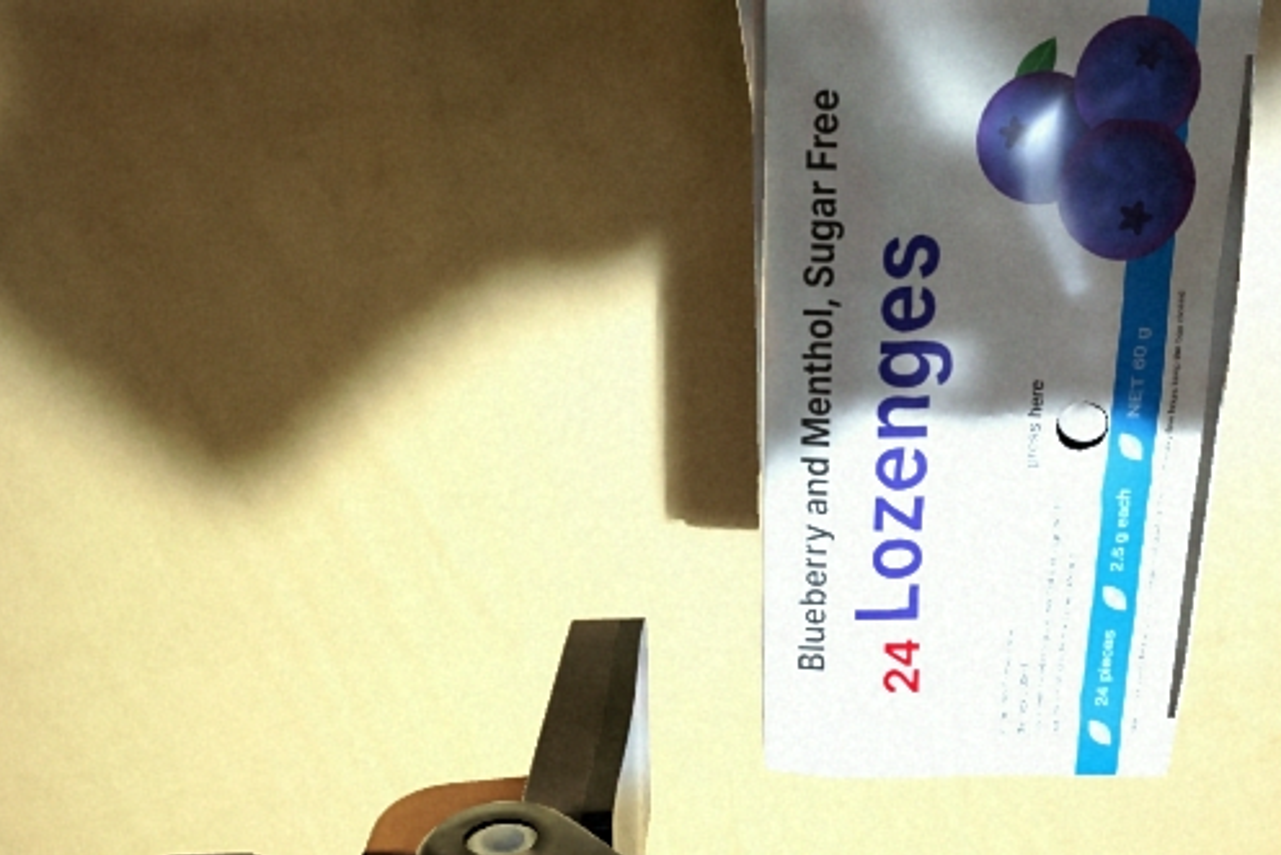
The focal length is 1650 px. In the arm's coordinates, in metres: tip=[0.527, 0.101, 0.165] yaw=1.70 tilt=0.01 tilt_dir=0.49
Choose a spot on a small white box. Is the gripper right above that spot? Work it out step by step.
Small white box: pixel (1024, 246)
Going straight down, the gripper lands at: (988, 429)
Error right in the image ≈ 0.003 m
Error up in the image ≈ 0.027 m
Image right, in the arm's axes = (cos(yaw), sin(yaw)) = (cos(1.70), sin(1.70)) = (-0.129, 0.992)
Image up, in the arm's axes = (-sin(yaw), cos(yaw)) = (-0.992, -0.129)
Move = error right · image right + error up · image up = 0.003 · (-0.129, 0.992) + 0.027 · (-0.992, -0.129) = (-0.027, -0.001) m
Goal = tip + move = (0.527, 0.101) + (-0.027, -0.001) = (0.500, 0.100) m
Length of the move = √((-0.027)² + (-0.001)²) = 0.027 m
Lined up (within 0.02 m)? 0.027 ≥ 0.02, so no
